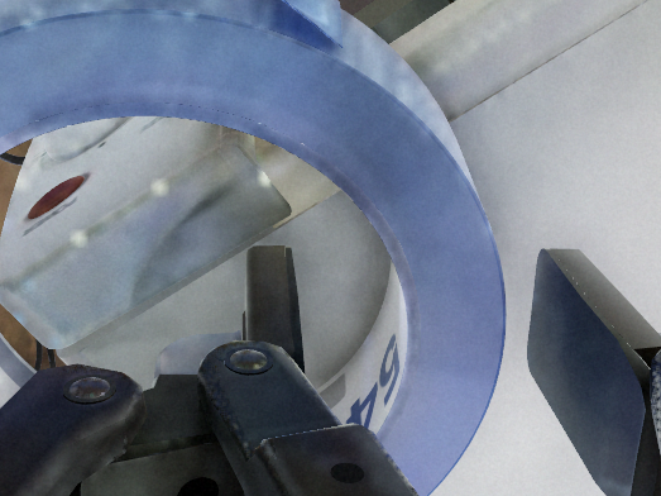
The blue tape roll near (86, 58) and point (517, 187) sit about 7.8 centimeters from each other.
In this image, the depth of point (429, 72) is roughly 16.9 centimeters.
Along the camera's viewing axis, the blue tape roll near (86, 58) is 13.7 centimeters out.
